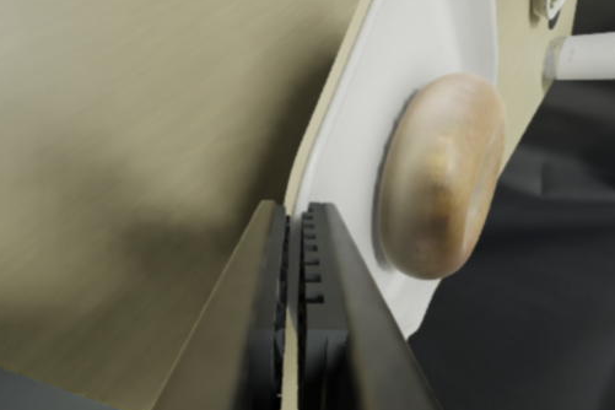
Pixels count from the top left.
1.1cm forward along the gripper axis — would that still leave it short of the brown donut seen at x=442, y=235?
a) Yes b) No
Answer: a)
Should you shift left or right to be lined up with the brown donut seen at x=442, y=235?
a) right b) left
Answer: a)
